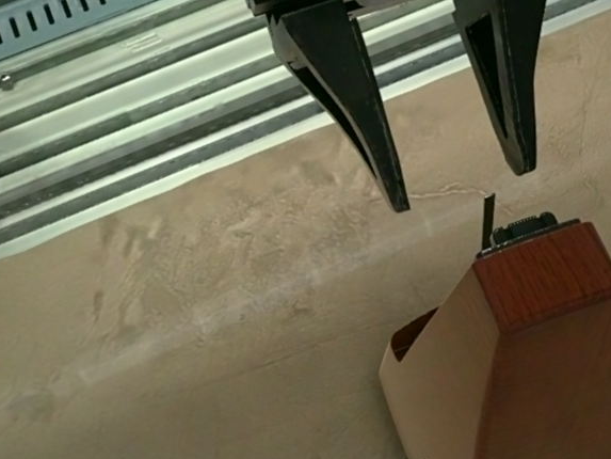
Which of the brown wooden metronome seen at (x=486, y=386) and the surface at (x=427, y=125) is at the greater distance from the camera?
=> The surface at (x=427, y=125)
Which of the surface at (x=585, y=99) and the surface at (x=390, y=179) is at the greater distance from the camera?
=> The surface at (x=585, y=99)
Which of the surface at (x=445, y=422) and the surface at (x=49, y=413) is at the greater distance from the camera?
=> The surface at (x=49, y=413)
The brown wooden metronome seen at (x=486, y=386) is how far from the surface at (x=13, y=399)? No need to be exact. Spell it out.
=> Twenty-eight centimetres
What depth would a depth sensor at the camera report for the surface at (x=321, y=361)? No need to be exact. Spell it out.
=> Forty-eight centimetres
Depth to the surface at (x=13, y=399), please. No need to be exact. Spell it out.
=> Forty-nine centimetres
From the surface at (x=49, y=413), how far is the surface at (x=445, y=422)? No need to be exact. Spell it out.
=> Twenty-two centimetres
